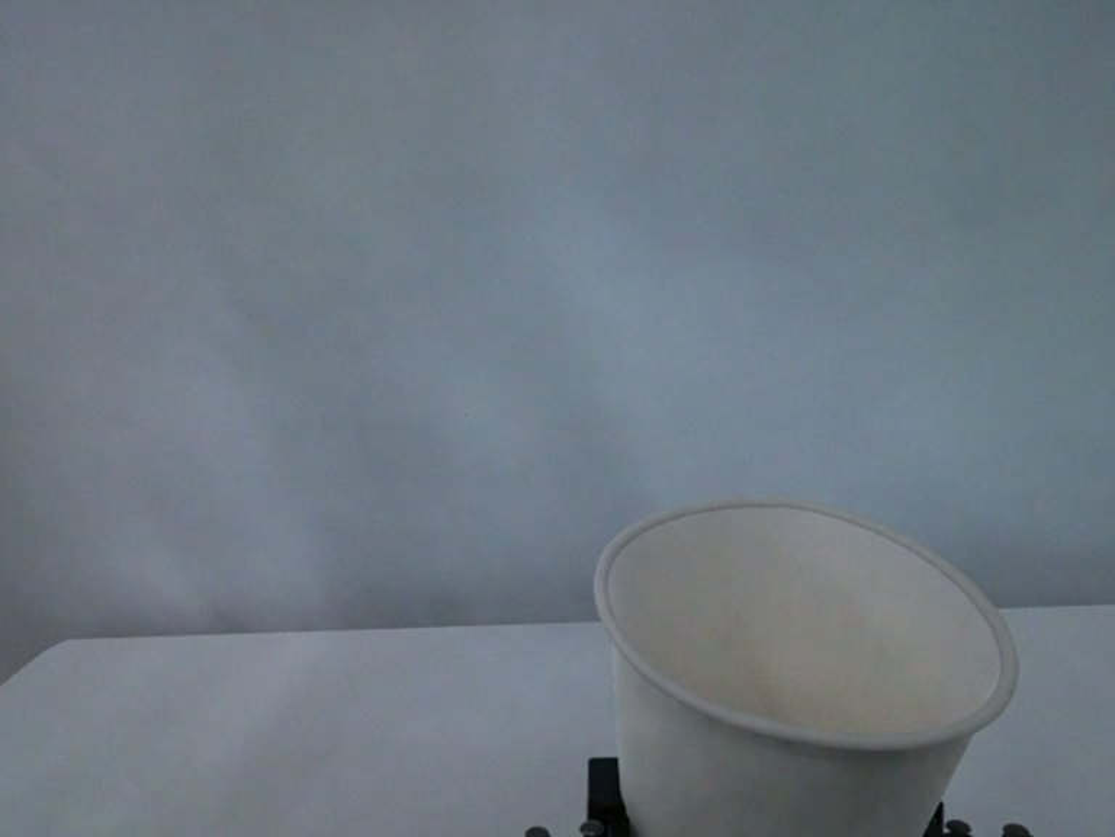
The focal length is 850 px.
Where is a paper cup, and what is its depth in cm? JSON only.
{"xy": [783, 695], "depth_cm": 19.7}
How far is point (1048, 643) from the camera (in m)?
0.402
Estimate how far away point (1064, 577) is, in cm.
43.0
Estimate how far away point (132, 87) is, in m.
0.511
